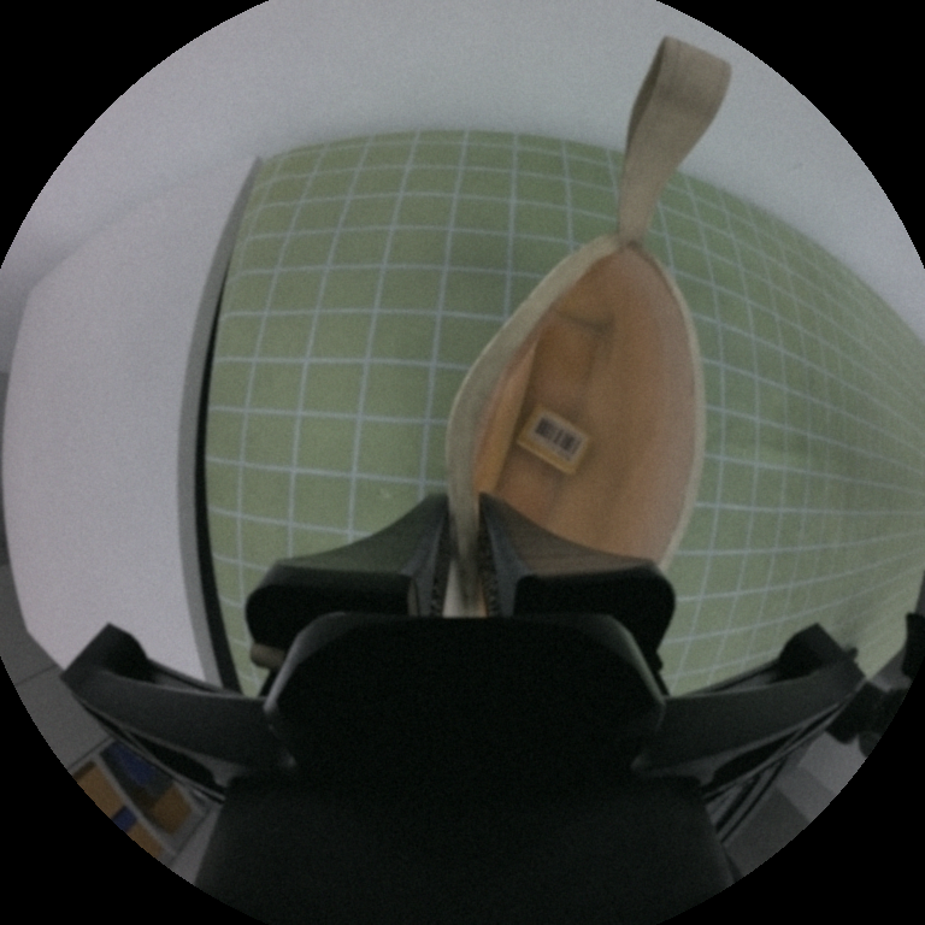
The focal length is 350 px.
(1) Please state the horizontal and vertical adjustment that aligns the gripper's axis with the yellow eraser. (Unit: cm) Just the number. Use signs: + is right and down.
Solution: [4.4, -0.9]
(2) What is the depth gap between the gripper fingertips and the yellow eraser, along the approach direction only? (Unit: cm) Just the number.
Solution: 6.2
